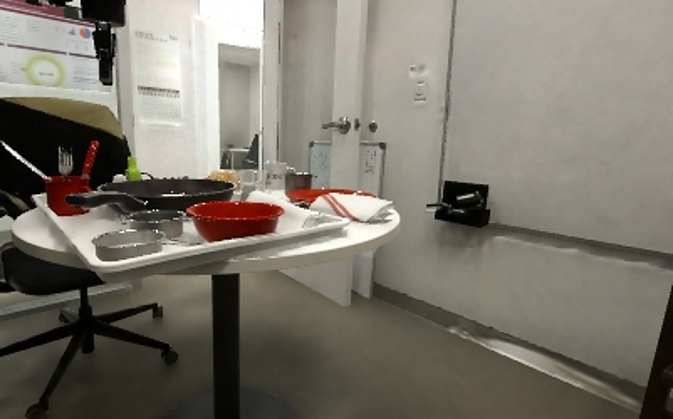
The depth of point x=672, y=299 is 3.1ft.
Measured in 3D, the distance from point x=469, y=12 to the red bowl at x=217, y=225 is 5.2ft.
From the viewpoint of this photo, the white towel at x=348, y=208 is 2.7ft away.
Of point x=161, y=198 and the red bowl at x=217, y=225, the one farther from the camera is point x=161, y=198.
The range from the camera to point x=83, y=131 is 4.8ft.
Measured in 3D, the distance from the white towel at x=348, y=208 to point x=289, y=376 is 3.0ft.
